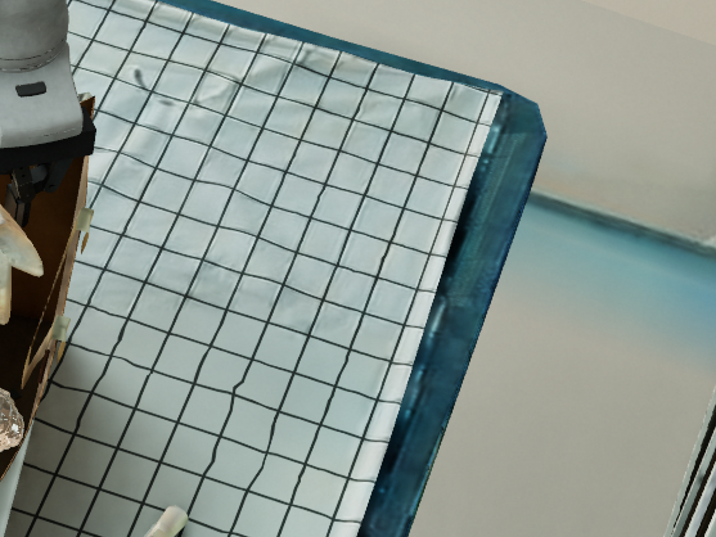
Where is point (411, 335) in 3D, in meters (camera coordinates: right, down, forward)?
(0.049, 0.061, 2.542)

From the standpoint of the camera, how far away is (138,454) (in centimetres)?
239.6

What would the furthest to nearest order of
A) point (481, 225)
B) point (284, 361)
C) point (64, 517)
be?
point (481, 225) > point (284, 361) > point (64, 517)

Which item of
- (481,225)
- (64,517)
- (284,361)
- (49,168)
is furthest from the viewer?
(481,225)

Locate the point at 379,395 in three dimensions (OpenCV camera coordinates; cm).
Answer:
(1.9, 11.2, 249.1)

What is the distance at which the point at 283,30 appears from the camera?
2.81 m

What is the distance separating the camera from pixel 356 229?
8.627 feet

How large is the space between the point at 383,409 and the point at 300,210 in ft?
0.82

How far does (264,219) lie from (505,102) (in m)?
0.32

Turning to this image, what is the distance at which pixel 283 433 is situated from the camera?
2.44 m

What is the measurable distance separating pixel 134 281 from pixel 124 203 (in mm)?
100

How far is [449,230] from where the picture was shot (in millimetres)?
2641

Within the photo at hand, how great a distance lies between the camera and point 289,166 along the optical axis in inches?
105.24

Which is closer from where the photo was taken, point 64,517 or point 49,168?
point 49,168

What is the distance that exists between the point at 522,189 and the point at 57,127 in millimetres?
852

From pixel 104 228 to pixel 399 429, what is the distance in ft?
1.11

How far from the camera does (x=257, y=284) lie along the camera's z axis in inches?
100.60

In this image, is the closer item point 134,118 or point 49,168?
point 49,168

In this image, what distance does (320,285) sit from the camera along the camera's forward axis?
2.57 metres

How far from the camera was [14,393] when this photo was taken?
2335 millimetres

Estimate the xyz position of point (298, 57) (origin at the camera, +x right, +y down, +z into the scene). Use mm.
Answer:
(-59, -209, 2780)

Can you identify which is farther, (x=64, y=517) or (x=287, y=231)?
(x=287, y=231)

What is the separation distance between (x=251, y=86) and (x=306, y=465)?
47.7cm
